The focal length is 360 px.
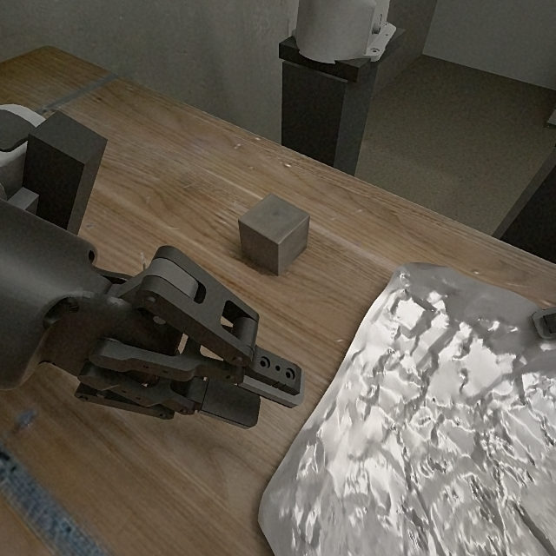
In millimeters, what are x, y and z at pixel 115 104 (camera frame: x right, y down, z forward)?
(-268, -287, 588)

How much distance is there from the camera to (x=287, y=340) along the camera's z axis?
33.9cm

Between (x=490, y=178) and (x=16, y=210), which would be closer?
(x=16, y=210)

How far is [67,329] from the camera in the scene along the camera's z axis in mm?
157

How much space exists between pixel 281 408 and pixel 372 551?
11.3cm

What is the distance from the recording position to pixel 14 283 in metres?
0.133

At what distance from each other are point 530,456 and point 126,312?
0.994 ft

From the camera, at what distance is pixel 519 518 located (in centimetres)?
24.7

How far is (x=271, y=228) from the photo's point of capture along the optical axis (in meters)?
0.351

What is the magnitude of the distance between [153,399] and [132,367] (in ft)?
0.119

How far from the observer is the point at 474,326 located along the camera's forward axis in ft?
1.018

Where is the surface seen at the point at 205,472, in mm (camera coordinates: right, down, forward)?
(-56, 149, 273)

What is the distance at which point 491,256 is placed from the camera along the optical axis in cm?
40.0

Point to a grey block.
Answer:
(269, 244)

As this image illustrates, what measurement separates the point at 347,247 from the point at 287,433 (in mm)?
213

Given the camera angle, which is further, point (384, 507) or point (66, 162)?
point (384, 507)

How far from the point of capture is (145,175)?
48.2cm

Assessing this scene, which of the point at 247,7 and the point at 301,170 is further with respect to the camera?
the point at 247,7
